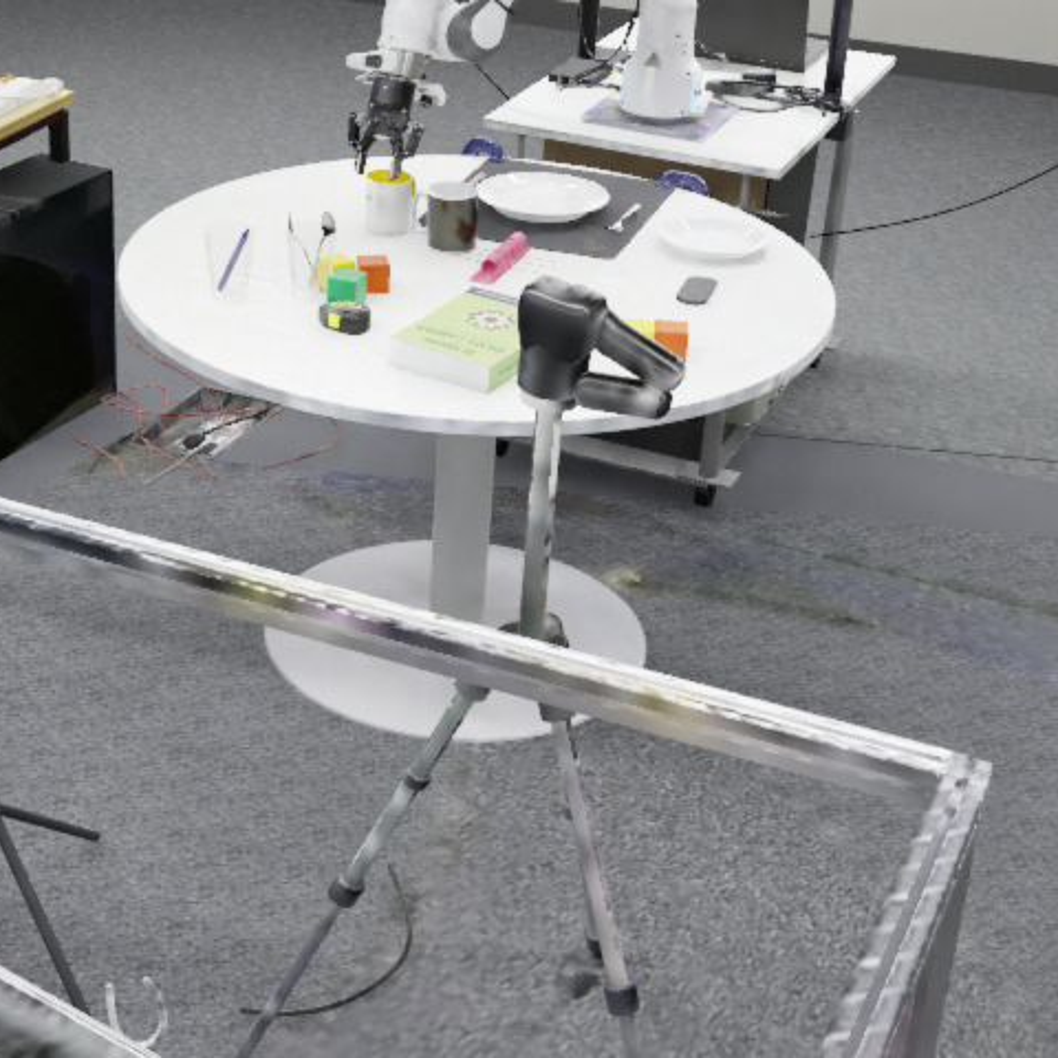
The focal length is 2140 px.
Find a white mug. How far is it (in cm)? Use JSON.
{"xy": [380, 221], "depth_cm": 370.5}
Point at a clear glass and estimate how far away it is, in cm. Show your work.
Pixel: (318, 265)
Edges: (311, 220), (311, 303)
Apparent size = 303 - 220 = 83 px
Actual size ≈ 13.6 cm
Depth = focal length × actual size / apparent size = 2140 × 13.6 / 83 = 350.7 cm
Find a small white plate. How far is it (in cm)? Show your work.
Pixel: (728, 236)
Edges: (661, 236), (768, 236)
Apparent size = 768 - 661 = 107 px
Actual size ≈ 18.6 cm
Depth = focal length × actual size / apparent size = 2140 × 18.6 / 107 = 372.0 cm
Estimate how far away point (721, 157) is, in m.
4.07
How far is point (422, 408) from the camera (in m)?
3.10
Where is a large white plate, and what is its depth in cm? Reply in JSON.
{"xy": [527, 197], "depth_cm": 387.0}
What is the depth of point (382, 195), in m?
3.68
